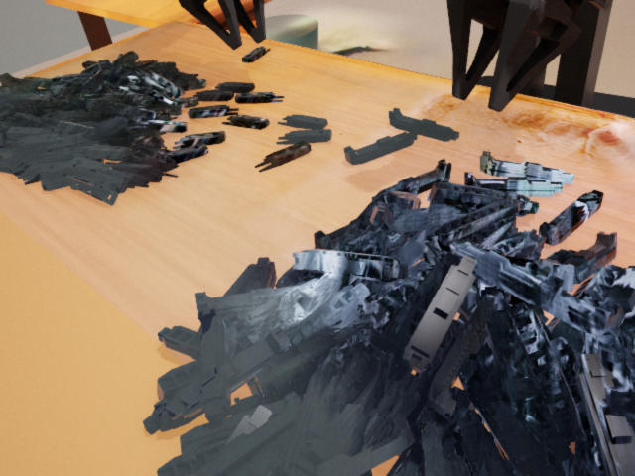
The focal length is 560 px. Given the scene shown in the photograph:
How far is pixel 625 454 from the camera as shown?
24.3 cm

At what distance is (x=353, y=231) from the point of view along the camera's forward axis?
0.41 meters

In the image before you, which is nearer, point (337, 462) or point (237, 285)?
point (337, 462)

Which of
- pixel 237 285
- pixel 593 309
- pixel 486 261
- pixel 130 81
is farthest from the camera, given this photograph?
pixel 130 81

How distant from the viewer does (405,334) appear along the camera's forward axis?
31.9 centimetres

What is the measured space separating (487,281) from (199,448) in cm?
18.4

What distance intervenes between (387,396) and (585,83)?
2.885 ft

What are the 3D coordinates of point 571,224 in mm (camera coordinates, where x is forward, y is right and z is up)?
(414, 189, 10)

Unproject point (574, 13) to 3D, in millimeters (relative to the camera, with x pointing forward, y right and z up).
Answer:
(405, 187, 163)

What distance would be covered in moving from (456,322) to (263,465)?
0.14m

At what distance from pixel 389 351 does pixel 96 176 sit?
35.3cm

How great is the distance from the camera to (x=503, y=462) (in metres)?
0.26

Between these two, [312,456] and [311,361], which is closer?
[312,456]

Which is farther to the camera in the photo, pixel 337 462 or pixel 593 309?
pixel 593 309

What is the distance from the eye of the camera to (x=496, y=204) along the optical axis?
1.311 ft

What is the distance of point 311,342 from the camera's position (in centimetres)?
32.2

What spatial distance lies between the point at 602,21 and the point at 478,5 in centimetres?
65.2

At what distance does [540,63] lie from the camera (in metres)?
0.41

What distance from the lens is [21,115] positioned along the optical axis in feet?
2.03

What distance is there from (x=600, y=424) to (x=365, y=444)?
0.358 feet

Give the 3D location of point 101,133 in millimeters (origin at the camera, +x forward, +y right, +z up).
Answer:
(587, -227, 110)

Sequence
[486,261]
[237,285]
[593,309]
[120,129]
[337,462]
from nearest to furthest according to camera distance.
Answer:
[337,462]
[593,309]
[486,261]
[237,285]
[120,129]

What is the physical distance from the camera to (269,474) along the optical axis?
0.27 meters
